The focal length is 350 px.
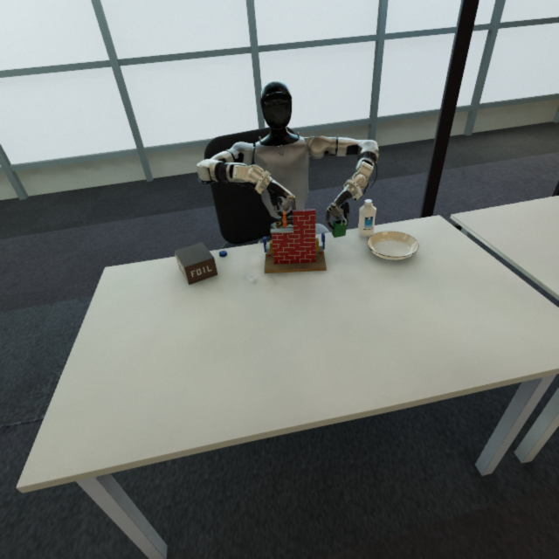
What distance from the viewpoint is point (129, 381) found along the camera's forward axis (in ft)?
2.944

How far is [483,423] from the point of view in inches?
59.59

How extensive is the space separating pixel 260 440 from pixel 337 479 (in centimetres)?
35.6

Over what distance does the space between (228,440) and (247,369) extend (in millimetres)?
192

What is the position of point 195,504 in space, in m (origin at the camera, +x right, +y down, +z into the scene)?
(-0.326, 0.869, 1.335)

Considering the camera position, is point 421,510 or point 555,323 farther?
point 421,510

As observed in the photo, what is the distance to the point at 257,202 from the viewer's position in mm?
1698

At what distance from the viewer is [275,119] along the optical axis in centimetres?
121.5

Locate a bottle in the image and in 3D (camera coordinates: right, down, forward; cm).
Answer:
[364, 227], at (33.6, -20.5, 136.3)

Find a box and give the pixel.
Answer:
[199, 268]

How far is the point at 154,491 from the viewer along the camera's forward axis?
4.538 feet

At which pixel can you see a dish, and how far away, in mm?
(394,247), 1297 mm

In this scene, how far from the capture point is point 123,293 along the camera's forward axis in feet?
3.932

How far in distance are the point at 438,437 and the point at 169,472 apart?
3.746 ft

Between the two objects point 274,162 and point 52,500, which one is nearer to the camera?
point 274,162

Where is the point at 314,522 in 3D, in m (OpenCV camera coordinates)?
(0.129, 0.887, 1.260)

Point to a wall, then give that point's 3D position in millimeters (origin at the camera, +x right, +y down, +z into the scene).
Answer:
(291, 254), at (42, -88, 1228)

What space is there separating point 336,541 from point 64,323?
199.3cm

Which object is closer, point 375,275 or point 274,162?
point 375,275

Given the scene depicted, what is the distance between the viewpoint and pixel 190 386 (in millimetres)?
871

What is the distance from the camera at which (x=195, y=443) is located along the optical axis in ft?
2.467
